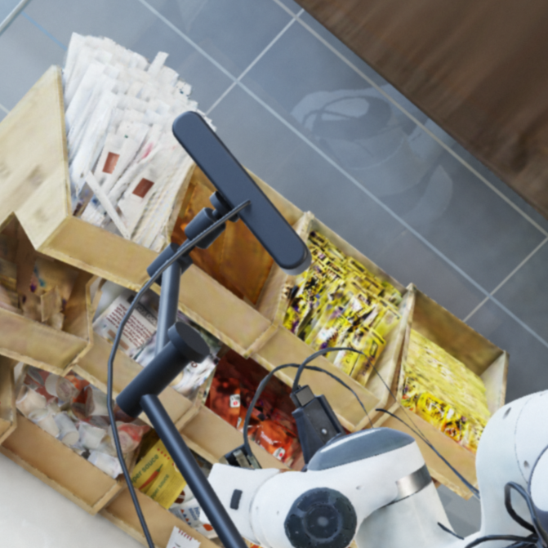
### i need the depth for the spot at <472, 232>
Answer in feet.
10.1 feet.

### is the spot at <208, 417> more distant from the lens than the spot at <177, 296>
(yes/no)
Yes.

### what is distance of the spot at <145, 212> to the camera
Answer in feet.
8.9 feet.

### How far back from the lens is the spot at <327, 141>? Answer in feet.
10.0 feet.

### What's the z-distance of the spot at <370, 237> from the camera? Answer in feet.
10.1 feet.

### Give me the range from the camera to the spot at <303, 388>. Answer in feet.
8.9 feet.

